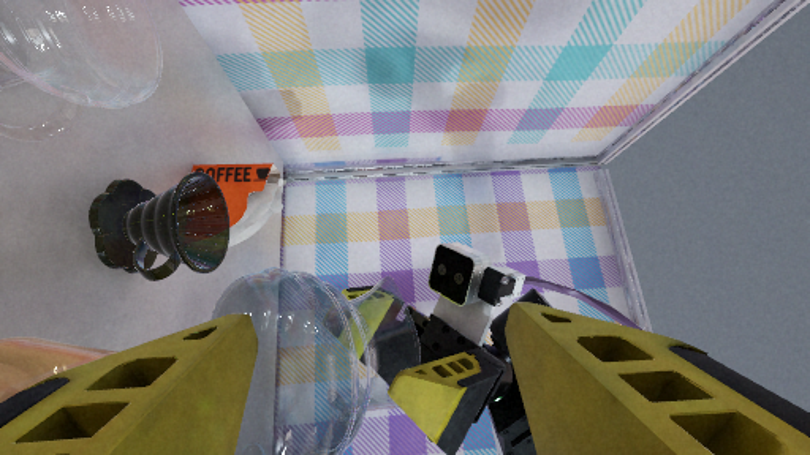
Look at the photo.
- To grab the dark green dripper at x=184, y=209, do I steer left or right?
- left
- The spot at pixel x=41, y=147 within 20 cm of the fingers' ends?
- nope
- Tell me the distance between the camera and the dark green dripper at x=184, y=209. I need it in cm. Roughly is fine.
- roughly 38 cm
- Left or right: where is the spot at pixel x=86, y=288 relative to the jaws?
- left
- Distance from the jaw tips to the spot at pixel x=86, y=288 along the approach axis (cm)? Roughly is fine.
- roughly 18 cm
- If you want to line up with the spot at pixel x=109, y=120, is it a left or a right move?
- left
